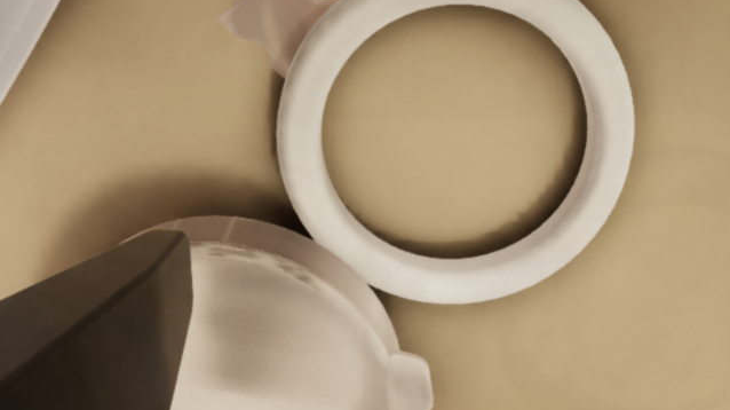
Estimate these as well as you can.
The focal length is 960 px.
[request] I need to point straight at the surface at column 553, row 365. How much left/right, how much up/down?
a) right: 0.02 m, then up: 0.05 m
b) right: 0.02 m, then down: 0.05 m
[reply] b) right: 0.02 m, then down: 0.05 m
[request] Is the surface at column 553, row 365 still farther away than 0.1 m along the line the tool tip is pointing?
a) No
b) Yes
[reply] a) No
